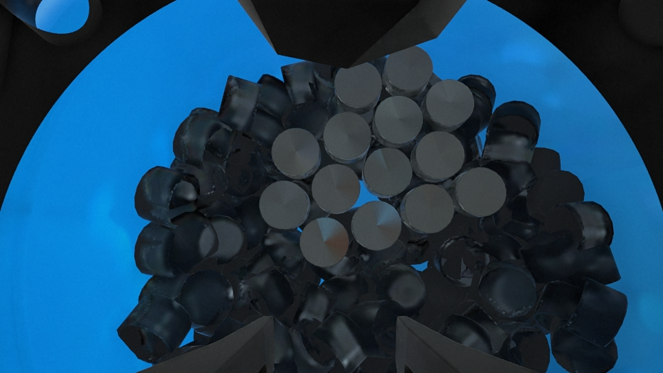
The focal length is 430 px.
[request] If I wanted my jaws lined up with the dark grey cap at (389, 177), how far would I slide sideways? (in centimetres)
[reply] Around 3.2 centimetres to the right.
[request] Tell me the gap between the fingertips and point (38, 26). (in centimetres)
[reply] Around 15.7 centimetres, I'd say.
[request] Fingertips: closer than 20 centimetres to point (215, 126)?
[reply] yes
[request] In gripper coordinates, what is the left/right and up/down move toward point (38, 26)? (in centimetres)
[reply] Move the gripper 11.2 centimetres to the left and 9.2 centimetres up.
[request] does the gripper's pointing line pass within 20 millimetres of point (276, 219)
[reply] no
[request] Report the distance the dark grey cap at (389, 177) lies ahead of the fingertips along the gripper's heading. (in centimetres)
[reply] Roughly 12.7 centimetres ahead of the tips.
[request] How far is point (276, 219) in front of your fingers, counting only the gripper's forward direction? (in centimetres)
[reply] That'd be 12.0 centimetres.
